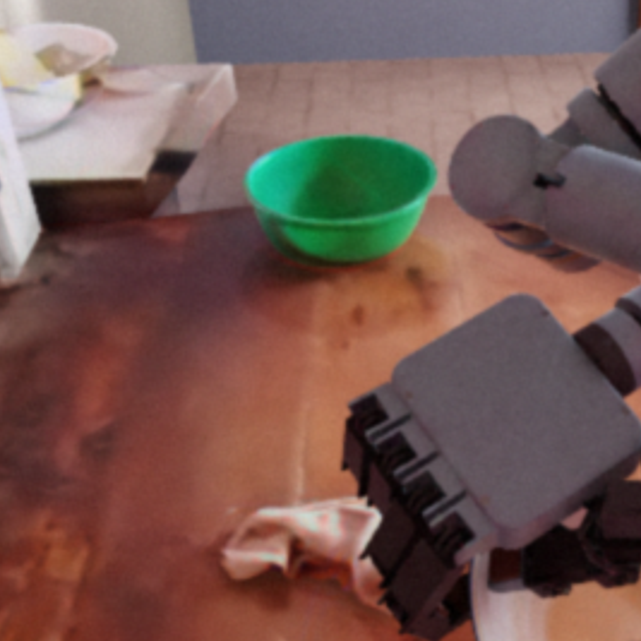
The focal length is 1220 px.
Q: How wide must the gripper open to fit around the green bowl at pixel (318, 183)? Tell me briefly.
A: About 0.6 feet.
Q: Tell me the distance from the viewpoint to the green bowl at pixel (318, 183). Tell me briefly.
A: Its depth is about 4.8 feet.
